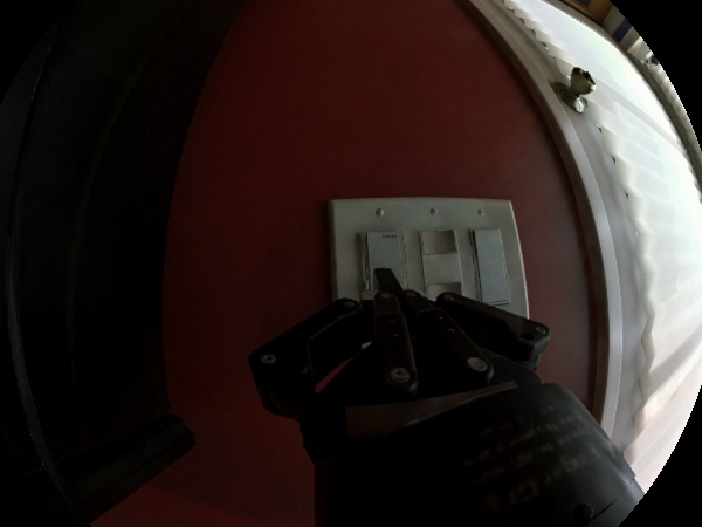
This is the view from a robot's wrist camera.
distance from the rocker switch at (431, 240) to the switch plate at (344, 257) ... 69 mm
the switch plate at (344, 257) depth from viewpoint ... 196 mm
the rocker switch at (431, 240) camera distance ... 199 mm
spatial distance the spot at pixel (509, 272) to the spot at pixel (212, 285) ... 252 mm
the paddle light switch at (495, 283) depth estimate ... 192 mm
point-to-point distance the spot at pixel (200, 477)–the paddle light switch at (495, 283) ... 321 mm
